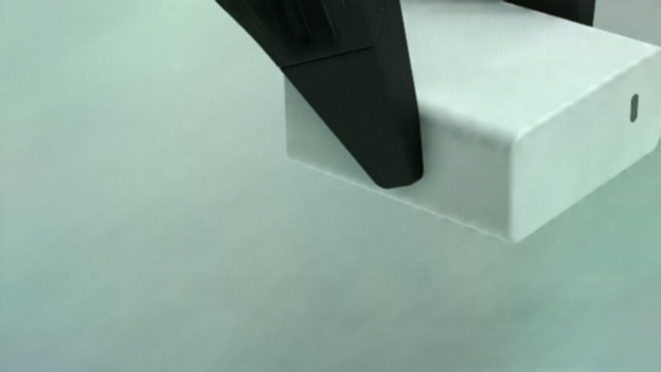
camera to the spot at 443,5 distance pls
[cm] Tell me briefly.
46.7 centimetres.
Not the pixel distance, the real one: how far is the spot at 583,347 from the spot at 370,304? [cm] Tell me briefly.
They're about 7.6 centimetres apart.
Camera distance of the spot at 212,323? [cm] Tell me briefly.
Depth: 55.9 centimetres.
Give me the direct distance from the spot at 531,37 to the spot at 443,5. [cm] Tell me briefly.
Around 2.6 centimetres.
